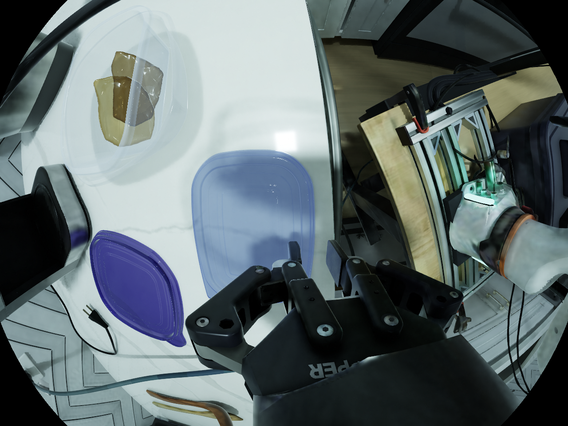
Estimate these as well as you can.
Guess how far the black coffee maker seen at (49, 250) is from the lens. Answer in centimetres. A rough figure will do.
17 centimeters

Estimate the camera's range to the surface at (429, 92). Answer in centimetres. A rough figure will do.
31 centimeters

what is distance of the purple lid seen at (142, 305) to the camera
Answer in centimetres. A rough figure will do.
23 centimeters

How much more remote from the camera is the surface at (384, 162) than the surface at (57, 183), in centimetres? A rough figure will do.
20 centimeters

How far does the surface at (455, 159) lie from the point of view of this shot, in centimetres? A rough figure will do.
32 centimeters

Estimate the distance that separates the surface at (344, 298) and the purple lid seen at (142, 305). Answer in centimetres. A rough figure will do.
29 centimeters

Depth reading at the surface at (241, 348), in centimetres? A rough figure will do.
7 centimeters

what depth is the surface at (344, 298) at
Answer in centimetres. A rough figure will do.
9 centimeters

